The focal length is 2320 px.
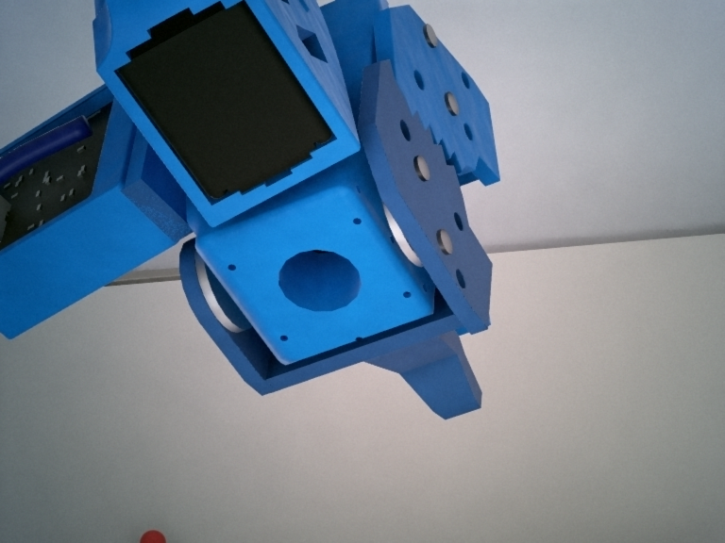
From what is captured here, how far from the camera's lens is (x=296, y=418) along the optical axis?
761mm

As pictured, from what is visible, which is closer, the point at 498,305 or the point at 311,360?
the point at 311,360

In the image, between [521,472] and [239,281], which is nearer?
[239,281]

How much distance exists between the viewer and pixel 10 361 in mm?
778

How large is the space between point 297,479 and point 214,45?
1.213 feet

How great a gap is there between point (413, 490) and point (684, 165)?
7.60 inches

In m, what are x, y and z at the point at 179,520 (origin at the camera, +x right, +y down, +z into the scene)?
(-0.056, 0.077, 0.716)

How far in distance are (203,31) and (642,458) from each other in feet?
1.329

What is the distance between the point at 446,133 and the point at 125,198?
0.062 meters

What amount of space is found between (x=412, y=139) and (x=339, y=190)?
0.022 m

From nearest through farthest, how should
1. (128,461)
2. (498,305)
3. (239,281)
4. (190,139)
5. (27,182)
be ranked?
(190,139), (239,281), (27,182), (128,461), (498,305)

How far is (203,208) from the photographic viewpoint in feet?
1.308

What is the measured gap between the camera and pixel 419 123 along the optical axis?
423 millimetres

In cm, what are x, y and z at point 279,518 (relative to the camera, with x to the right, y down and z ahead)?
(-2.6, 7.7, 71.9)

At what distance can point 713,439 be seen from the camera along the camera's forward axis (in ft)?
2.505

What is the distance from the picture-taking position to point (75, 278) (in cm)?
43.1

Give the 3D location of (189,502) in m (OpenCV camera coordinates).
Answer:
(-0.054, 0.072, 0.723)

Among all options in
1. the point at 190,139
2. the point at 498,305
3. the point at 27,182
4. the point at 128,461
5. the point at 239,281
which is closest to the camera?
the point at 190,139

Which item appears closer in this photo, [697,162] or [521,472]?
[521,472]

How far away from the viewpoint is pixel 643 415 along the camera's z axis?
30.40 inches

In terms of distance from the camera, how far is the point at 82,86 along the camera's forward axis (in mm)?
777

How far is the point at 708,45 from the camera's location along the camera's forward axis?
828 mm

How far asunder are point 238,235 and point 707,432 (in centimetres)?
38.7
